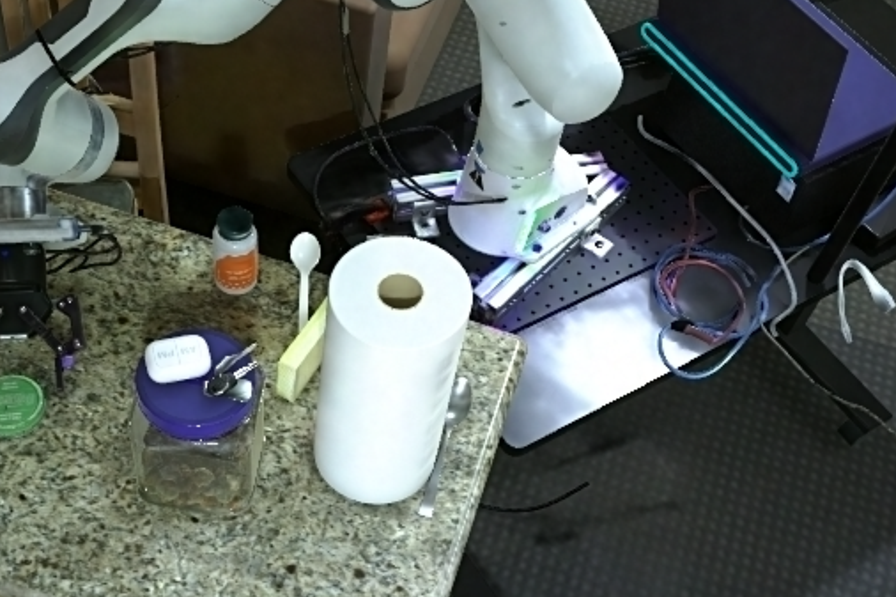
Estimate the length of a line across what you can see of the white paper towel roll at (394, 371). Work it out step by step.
Physical size ~ 12.8 cm
Opposite edges: (322, 354), (452, 385)
Size in pixels = sqrt((452 - 322)**2 + (385 - 354)**2) = 134 px
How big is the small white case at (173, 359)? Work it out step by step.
Physical size ~ 6.0 cm
Opposite edges: (145, 364), (208, 353)
Size in pixels = sqrt((208 - 145)**2 + (364 - 353)**2) = 64 px
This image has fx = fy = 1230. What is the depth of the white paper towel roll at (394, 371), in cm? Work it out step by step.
Distance = focal length * physical size / size in pixels = 1230 * 12.8 / 134 = 117.5 cm
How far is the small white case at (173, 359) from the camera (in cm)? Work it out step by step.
Distance = focal length * physical size / size in pixels = 1230 * 6.0 / 64 = 115.3 cm
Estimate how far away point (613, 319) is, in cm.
174.9
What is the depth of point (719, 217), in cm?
187.5
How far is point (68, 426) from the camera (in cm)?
132.2
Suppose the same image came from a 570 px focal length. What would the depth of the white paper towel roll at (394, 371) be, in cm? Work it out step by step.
Distance = focal length * physical size / size in pixels = 570 * 12.8 / 134 = 54.4 cm
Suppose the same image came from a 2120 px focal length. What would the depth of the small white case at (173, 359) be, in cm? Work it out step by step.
Distance = focal length * physical size / size in pixels = 2120 * 6.0 / 64 = 198.8 cm
